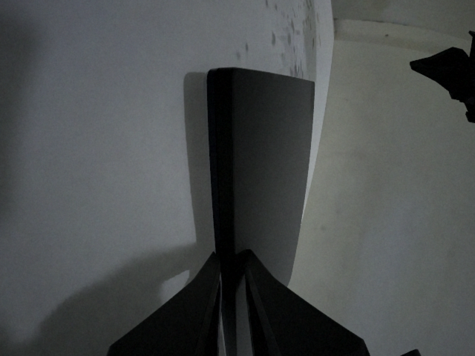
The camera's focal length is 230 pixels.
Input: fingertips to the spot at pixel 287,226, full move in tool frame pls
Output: right by 52 mm, down by 43 mm and forward by 86 mm
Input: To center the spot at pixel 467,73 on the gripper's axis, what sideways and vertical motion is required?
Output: right by 248 mm and up by 128 mm
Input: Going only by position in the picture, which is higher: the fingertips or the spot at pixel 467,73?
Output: the spot at pixel 467,73
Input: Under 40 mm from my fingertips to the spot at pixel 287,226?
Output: no
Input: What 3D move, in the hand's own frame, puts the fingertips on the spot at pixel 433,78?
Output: right by 229 mm, up by 115 mm and forward by 114 mm
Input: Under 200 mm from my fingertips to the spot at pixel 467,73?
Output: no
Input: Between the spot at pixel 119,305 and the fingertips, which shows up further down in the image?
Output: the spot at pixel 119,305
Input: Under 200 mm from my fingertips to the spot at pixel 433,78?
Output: no
